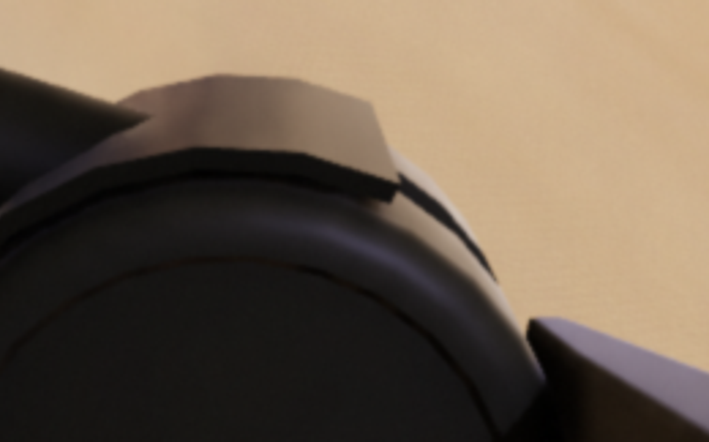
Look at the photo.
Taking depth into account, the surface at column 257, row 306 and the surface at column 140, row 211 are 0.9cm apart.
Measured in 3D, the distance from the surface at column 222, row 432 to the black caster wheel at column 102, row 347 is 0.9cm.
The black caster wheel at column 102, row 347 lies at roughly 8.8cm from the camera.
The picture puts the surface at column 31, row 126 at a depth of 9.5cm.
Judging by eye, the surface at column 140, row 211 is 8.6cm from the camera.
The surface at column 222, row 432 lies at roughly 8.9cm from the camera.
